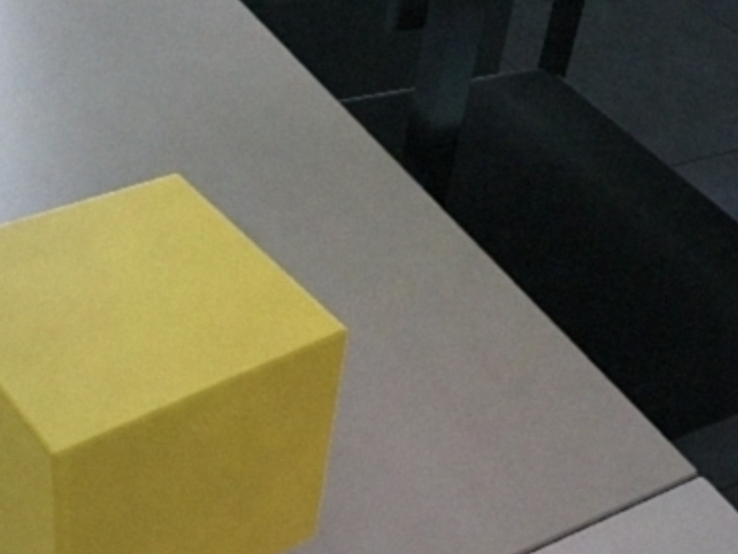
Looking at this photo, what's the depth of the yellow cube @ (x=166, y=466), in m?
Answer: 0.210
Say which is more distant from the camera: the spot at (x=654, y=464) or the spot at (x=96, y=435).
Answer: spot at (x=654, y=464)
Report the depth value at the spot at (x=290, y=229). (in m)
Answer: 0.450
checking depth order, the spot at (x=375, y=431) or the spot at (x=316, y=89) nearer the camera?
Answer: spot at (x=375, y=431)
From this vantage point, how far off is the spot at (x=389, y=316), in m?
Answer: 0.417
What depth does the camera see the spot at (x=494, y=348) at, in m?
Answer: 0.411
